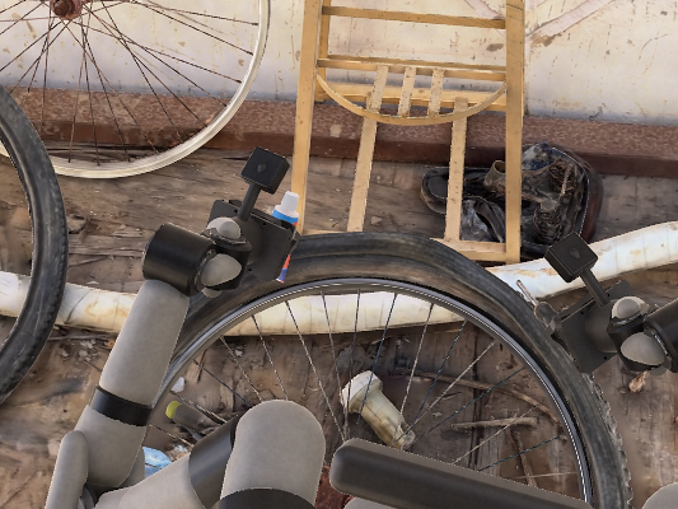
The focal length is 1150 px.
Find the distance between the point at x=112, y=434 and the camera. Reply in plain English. The point at x=112, y=434 is at a depth of 1.16 m.
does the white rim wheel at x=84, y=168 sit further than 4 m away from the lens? No.
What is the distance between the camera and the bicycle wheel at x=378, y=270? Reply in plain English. The z-distance from the camera to the bicycle wheel at x=378, y=270 is 1.48 m.
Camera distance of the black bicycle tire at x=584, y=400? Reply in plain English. By my estimate, the black bicycle tire at x=584, y=400 is 1.40 m from the camera.
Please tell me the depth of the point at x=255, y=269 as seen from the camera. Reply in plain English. The distance between the lens and the point at x=255, y=269 is 1.33 m.
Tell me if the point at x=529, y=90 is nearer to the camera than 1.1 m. No.
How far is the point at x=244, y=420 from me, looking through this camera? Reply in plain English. The z-distance from the camera to the point at x=244, y=420 is 1.00 m.
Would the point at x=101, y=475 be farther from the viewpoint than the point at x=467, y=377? No.
